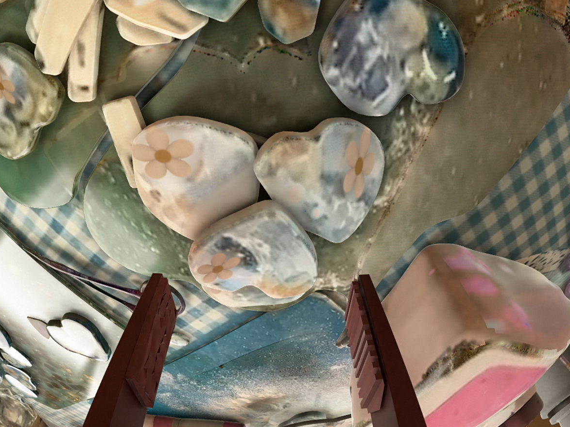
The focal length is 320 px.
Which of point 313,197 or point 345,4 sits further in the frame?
point 313,197

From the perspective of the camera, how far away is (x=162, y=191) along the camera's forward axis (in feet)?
0.358

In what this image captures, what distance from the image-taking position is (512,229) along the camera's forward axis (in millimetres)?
149

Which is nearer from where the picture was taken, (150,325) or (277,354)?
(150,325)

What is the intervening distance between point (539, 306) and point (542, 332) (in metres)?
0.025

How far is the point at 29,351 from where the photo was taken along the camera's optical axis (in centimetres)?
20.7

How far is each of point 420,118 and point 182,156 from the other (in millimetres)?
88

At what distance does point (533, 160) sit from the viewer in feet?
0.417

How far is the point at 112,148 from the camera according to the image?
0.114 meters

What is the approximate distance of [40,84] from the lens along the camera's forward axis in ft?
0.301

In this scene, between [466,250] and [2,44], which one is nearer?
[2,44]

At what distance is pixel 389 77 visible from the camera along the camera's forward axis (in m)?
0.096

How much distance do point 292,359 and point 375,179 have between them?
0.453ft

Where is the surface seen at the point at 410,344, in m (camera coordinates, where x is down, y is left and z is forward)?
(0.056, -0.054, 0.122)

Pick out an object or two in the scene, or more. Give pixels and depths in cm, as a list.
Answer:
- narrow beige bar (87, 51): 9.0 cm
- heart (237, 239): 11.2 cm

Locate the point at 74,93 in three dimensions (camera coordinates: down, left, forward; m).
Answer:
(-0.046, 0.080, 0.097)

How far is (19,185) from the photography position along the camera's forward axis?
0.394 ft

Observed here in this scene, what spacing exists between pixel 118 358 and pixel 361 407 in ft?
0.246
